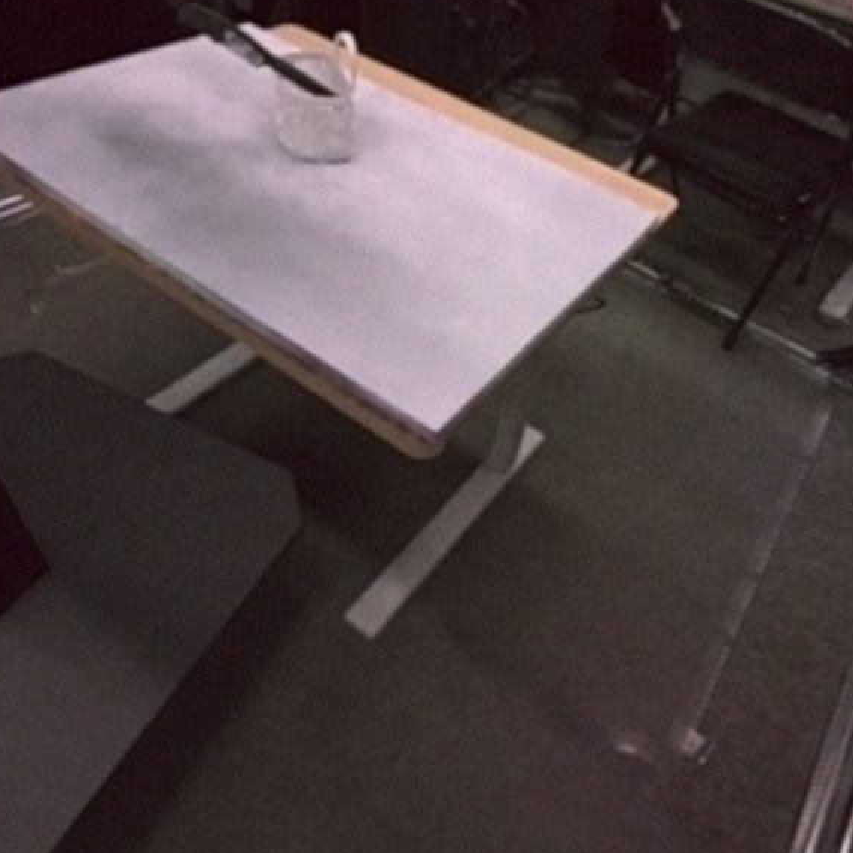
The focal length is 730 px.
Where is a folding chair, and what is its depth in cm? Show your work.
Pixel: (725, 160)
Edge pixels: (637, 148), (842, 192)
Apparent span = sqrt((842 - 637)^2 + (192 - 148)^2) = 210 px
Real span: about 46.1 cm
Distance = focal length * real span / apparent span = 730 * 46.1 / 210 = 160.3 cm
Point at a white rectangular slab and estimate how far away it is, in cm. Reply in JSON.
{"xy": [420, 328], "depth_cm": 75.3}
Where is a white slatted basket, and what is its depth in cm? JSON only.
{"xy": [335, 145], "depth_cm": 99.4}
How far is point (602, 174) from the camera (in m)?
1.093
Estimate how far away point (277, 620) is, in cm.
104.9
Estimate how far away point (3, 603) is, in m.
0.853
